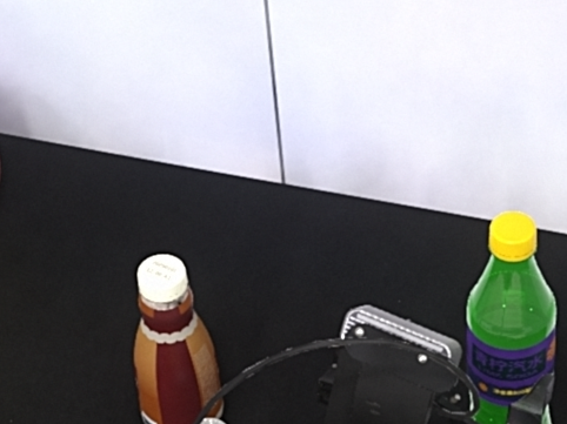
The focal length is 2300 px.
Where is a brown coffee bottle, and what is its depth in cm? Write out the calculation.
Pixel: (185, 347)
Opposite edges: (134, 354), (212, 343)
Apparent size = √((212 - 134)² + (354 - 343)²) = 79 px
True size ≈ 5.6 cm
Distance from the camera = focal length × true size / apparent size = 2300 × 5.6 / 79 = 163.0 cm
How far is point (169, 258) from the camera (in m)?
1.607
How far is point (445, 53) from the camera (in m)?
1.737
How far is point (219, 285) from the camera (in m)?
1.809
